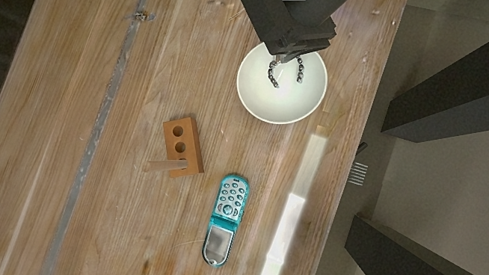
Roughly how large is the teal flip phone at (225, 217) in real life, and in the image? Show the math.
True size ~ 15.9 cm
Endpoints: (212, 266), (238, 176)
Apparent size = sqrt((238 - 212)**2 + (266 - 176)**2) = 94 px
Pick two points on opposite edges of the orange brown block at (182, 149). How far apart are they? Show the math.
True size ~ 9.9 cm
Endpoints: (178, 119), (187, 175)
Apparent size = sqrt((187 - 178)**2 + (175 - 119)**2) = 57 px
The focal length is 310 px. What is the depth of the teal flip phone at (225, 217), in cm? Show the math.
Depth = focal length * true size / apparent size = 310 * 15.9 / 94 = 52.4 cm
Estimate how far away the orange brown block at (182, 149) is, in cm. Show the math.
Depth = focal length * true size / apparent size = 310 * 9.9 / 57 = 53.8 cm
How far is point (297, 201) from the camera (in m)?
0.523
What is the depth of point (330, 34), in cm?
37.7
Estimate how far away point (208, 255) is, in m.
0.530
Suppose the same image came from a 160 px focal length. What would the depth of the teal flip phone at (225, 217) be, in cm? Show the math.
Depth = focal length * true size / apparent size = 160 * 15.9 / 94 = 27.1 cm
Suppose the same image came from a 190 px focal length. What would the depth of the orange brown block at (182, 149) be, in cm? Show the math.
Depth = focal length * true size / apparent size = 190 * 9.9 / 57 = 33.0 cm
